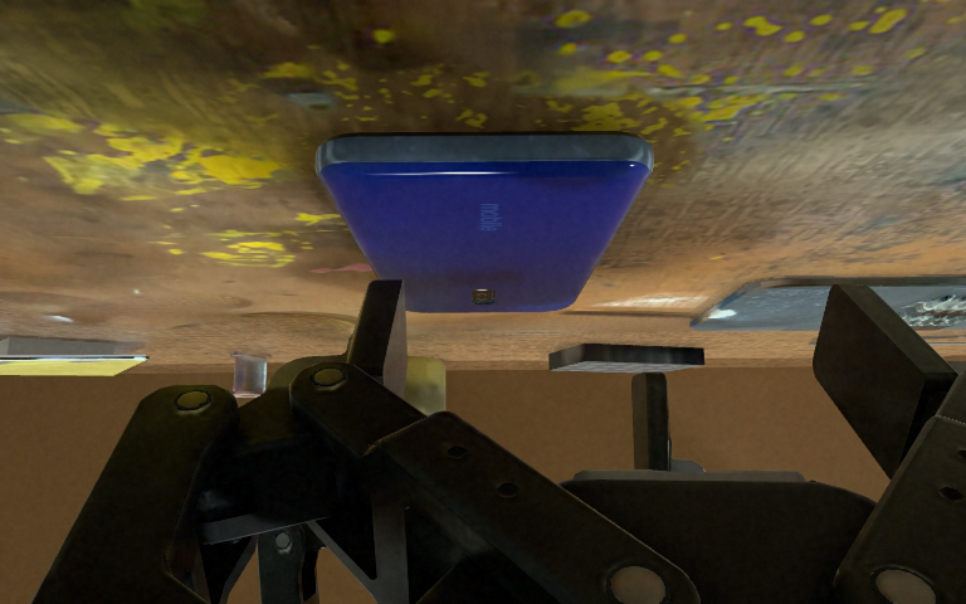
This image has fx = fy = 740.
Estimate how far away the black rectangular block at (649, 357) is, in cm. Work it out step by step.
Physical size ≈ 10.6 cm
Opposite edges: (548, 357), (704, 357)
Apparent size = 704 - 548 = 156 px
Depth = focal length × physical size / apparent size = 740 × 10.6 / 156 = 50.3 cm
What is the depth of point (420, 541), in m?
0.093
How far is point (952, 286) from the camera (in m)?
0.310
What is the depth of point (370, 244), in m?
0.225
